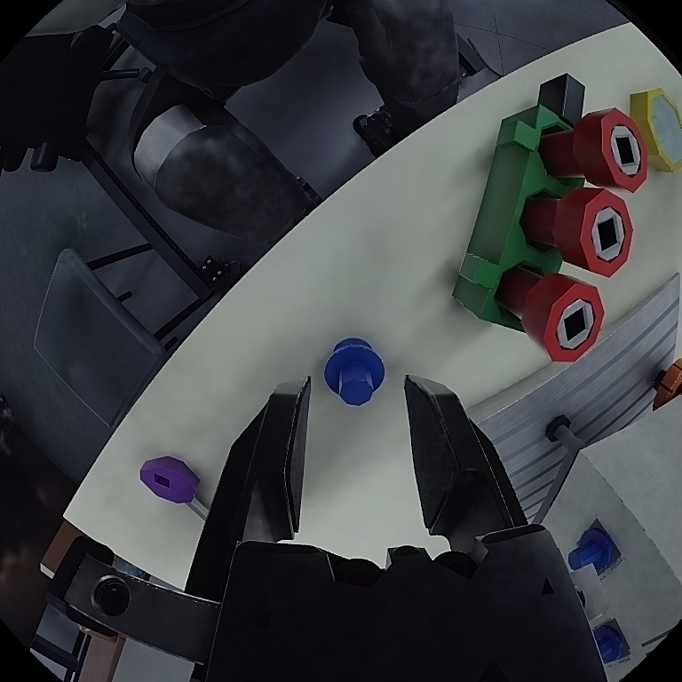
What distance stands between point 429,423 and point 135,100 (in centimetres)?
117.9

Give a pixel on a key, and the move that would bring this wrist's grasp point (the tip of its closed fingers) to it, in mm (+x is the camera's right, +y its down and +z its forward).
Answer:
(159, 477), offset (-124, 75, 55)

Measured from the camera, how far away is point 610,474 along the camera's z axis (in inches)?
3.40

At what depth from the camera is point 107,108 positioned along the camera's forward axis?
1.935ft

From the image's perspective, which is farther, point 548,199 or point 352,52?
point 352,52

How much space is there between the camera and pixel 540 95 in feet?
0.23

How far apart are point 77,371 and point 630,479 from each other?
861mm

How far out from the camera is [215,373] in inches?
5.21

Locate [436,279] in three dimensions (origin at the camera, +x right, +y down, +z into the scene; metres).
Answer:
(0.038, -0.025, 0.115)

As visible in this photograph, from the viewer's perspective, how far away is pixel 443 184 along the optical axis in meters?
0.10

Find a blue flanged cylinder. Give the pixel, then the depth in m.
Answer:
[356, 383], 0.101 m

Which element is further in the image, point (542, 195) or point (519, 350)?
point (519, 350)

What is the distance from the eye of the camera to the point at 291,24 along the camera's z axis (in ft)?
0.39

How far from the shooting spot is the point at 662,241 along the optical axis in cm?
10.0

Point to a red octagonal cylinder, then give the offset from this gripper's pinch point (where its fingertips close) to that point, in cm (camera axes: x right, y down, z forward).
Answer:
[555,325], offset (4.9, -1.8, -4.3)

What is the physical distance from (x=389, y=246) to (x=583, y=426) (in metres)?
0.16

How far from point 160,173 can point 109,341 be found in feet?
1.55

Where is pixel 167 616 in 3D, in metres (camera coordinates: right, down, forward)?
(-0.021, 0.033, 0.021)

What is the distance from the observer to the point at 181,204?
20.5 centimetres

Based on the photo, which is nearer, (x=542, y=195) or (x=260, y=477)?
(x=260, y=477)
